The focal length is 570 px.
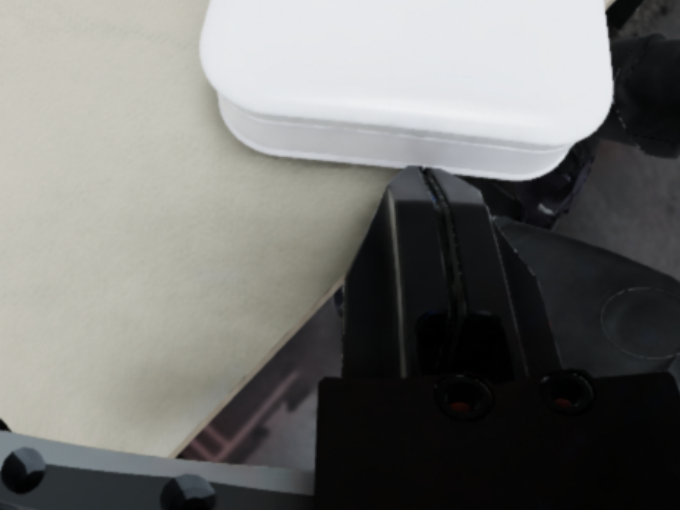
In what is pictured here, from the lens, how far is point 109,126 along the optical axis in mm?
133

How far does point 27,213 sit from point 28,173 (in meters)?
0.010

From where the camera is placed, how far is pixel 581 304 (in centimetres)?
26.2

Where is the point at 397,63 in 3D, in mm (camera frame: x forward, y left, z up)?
(106, -11, 37)

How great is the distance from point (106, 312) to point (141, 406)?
0.023 m

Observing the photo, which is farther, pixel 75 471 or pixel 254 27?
pixel 254 27

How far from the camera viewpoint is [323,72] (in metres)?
0.105

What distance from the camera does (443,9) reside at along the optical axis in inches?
4.27

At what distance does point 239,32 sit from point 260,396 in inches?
32.12

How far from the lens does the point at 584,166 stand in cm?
65.0

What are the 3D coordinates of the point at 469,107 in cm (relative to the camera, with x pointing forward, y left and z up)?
(10.5, -2.5, 2.8)

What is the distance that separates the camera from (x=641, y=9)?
1022 millimetres

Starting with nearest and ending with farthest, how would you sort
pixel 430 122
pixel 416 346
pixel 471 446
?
pixel 471 446, pixel 416 346, pixel 430 122

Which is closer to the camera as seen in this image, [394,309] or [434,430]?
[434,430]

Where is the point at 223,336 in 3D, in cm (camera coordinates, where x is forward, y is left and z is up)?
(12.4, 2.6, -1.8)

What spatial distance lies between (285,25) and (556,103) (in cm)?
5.7

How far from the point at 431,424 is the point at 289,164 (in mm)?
95

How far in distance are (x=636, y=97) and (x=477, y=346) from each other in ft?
1.298

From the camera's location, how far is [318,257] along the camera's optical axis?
0.128 m

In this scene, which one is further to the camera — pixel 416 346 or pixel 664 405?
pixel 416 346

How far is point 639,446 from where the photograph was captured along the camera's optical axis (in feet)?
0.140

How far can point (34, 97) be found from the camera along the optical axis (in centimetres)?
13.5

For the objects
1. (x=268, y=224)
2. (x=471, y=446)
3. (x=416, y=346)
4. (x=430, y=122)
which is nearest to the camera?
(x=471, y=446)
